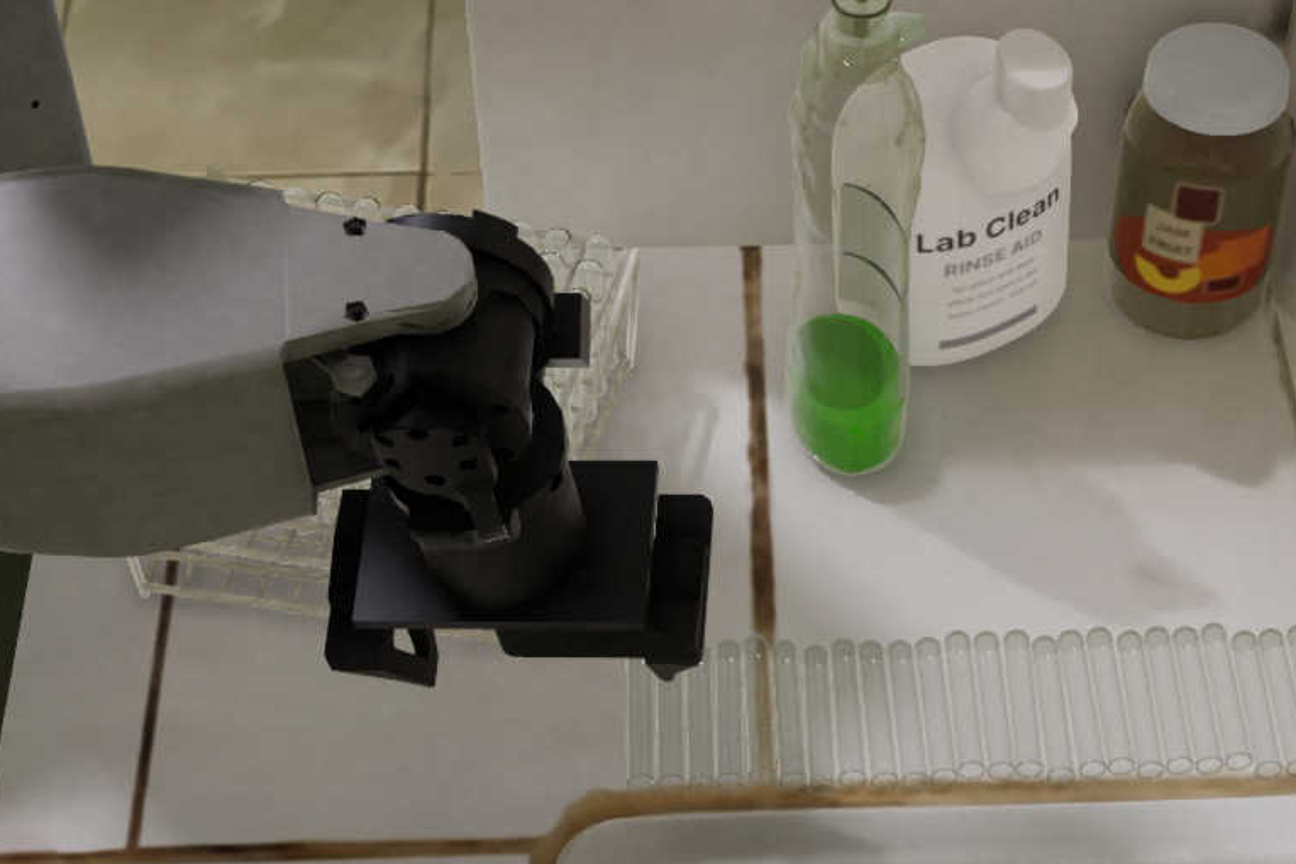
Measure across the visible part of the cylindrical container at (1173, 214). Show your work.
True span ~ 7.5 cm
Opposite edges: (1111, 205), (1276, 231)
Span in pixels = sqrt((1276 - 1111)**2 + (231 - 205)**2) = 167 px
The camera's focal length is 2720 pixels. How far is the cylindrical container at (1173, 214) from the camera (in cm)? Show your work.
Distance from the camera = focal length * true span / span in pixels = 2720 * 7.5 / 167 = 122.2 cm
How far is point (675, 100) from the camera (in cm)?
122.2
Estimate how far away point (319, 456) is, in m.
0.870
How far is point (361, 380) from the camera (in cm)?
80.2
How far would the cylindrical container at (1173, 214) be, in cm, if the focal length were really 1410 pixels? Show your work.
Distance from the camera = focal length * true span / span in pixels = 1410 * 7.5 / 167 = 63.3 cm
